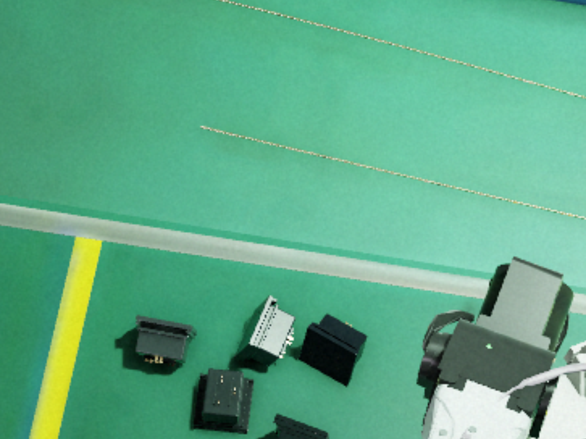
Question: What's the range from the camera to the point at (141,123)? Give it in cm. No need to be exact.
Answer: 215

Question: Not the pixel distance, the real one: how far is the black block at (302,438) from the point at (394,86)? Give it in cm. No need to be exact.
Answer: 34

Question: Need depth of the point at (575,179) from the camera. Give it in cm. No need to be exact.
Answer: 213

Question: Not the pixel distance, the real one: how far is the point at (141,123) from the point at (238,144)? Give it in cm. No need to be exact.
Answer: 8

